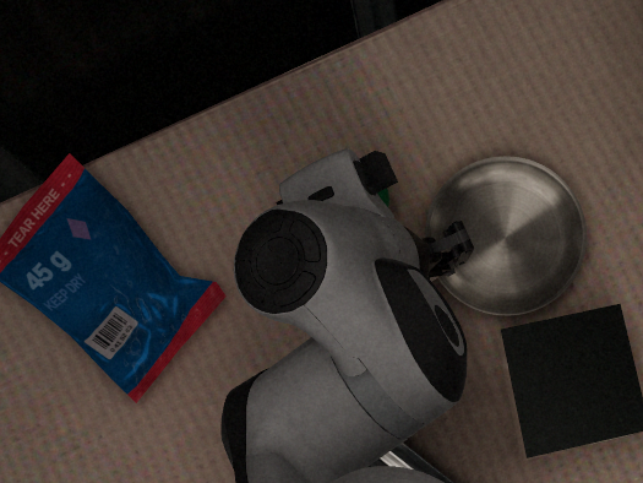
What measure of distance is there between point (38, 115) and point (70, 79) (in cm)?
8.3

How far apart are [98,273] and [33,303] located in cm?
6.8

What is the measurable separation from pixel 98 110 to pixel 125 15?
25.1 cm

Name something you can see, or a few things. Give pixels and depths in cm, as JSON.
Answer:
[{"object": "black box", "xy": [551, 379], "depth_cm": 126.6}, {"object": "blue bag", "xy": [69, 259], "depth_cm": 136.9}]

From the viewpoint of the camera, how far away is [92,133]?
1.89m

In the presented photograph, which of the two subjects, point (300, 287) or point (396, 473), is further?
point (300, 287)

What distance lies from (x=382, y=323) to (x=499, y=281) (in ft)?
1.20

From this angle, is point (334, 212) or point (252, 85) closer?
point (334, 212)

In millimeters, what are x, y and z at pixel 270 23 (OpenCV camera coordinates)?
(-60, -256, 1823)

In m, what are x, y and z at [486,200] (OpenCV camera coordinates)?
(0.148, -0.037, 1.377)

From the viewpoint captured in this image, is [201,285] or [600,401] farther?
[201,285]

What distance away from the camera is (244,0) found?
1.72 meters

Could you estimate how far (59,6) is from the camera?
150.6cm

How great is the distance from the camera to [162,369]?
1368mm

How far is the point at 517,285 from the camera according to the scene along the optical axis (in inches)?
53.64

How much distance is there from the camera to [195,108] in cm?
198.9

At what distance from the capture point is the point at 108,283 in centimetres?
135.6

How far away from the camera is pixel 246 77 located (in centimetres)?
196.9
